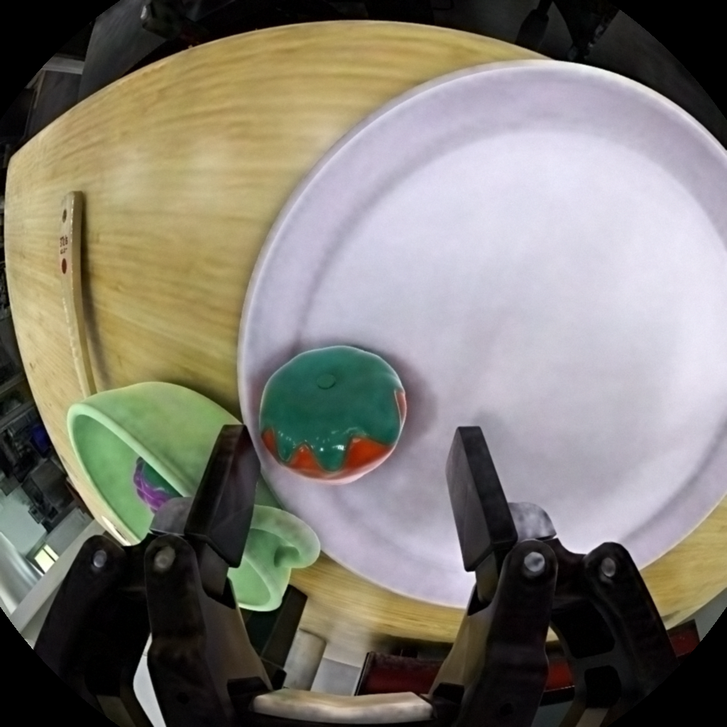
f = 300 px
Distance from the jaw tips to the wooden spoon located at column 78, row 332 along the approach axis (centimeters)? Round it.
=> ~6 cm
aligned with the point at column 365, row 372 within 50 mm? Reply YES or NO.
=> YES
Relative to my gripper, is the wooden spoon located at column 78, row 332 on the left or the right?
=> left
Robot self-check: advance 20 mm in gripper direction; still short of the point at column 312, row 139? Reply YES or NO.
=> YES
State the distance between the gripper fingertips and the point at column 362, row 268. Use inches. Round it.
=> ~2 in
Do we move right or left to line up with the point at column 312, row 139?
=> left
